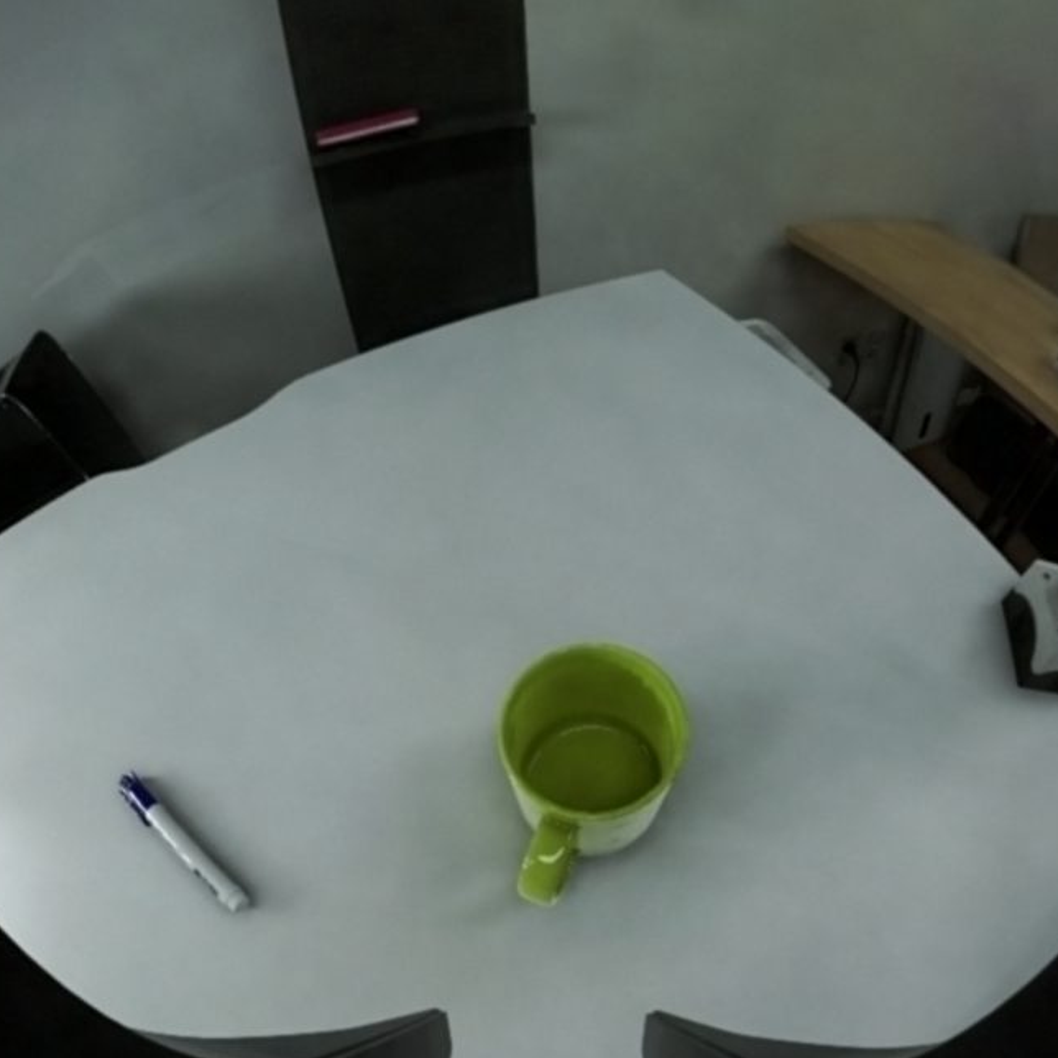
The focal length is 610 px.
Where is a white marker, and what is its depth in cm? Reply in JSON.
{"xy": [197, 863], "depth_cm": 30.3}
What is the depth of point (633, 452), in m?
0.502
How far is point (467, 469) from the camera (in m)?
0.496
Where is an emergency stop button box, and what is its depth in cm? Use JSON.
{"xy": [1040, 610], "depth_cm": 34.8}
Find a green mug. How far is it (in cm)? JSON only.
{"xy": [588, 779], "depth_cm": 34.2}
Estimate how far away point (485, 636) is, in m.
0.406
